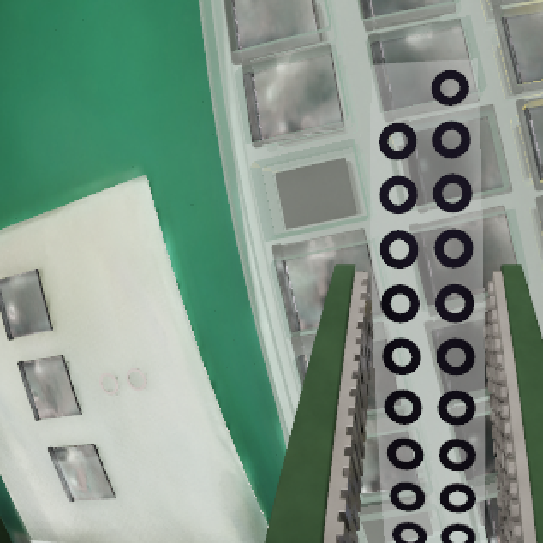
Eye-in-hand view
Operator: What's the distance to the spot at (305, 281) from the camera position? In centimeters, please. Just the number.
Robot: 16.3
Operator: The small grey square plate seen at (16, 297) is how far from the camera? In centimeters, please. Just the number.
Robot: 23.4
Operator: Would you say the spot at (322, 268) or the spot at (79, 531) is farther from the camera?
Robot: spot at (79, 531)
